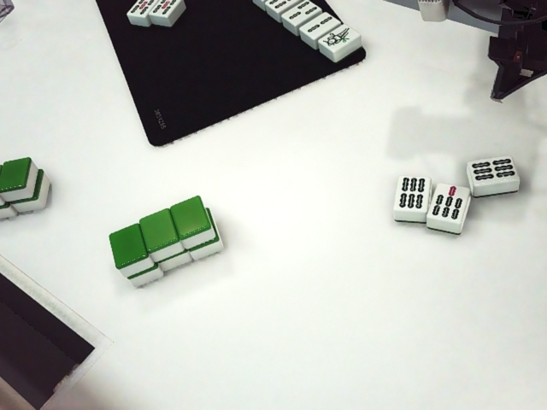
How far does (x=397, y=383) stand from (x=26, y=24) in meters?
0.781

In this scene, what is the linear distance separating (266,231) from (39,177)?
0.920 ft

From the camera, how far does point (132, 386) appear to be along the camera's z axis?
608 mm

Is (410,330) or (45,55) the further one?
(45,55)

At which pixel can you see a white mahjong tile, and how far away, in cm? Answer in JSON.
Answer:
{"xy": [328, 47], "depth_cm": 79.4}

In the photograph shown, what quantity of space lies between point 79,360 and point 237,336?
15.6 centimetres

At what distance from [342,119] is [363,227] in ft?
0.507

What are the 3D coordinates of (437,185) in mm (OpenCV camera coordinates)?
(161, -19, 645)

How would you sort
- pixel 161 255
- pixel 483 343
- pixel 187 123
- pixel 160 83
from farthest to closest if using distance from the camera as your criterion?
pixel 160 83 → pixel 187 123 → pixel 161 255 → pixel 483 343

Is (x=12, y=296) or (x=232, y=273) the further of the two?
(x=12, y=296)

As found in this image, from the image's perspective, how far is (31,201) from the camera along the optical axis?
75.1cm

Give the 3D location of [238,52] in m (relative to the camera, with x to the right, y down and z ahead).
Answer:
(-0.046, -0.198, 0.857)

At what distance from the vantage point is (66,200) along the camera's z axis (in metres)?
0.767

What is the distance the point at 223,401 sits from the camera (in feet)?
1.907

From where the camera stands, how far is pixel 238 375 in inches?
23.34

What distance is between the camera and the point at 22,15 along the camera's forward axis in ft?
3.351

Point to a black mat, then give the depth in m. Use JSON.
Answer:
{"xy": [237, 74], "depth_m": 0.831}

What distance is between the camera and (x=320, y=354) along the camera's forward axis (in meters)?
0.588

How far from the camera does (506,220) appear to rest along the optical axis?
632 mm
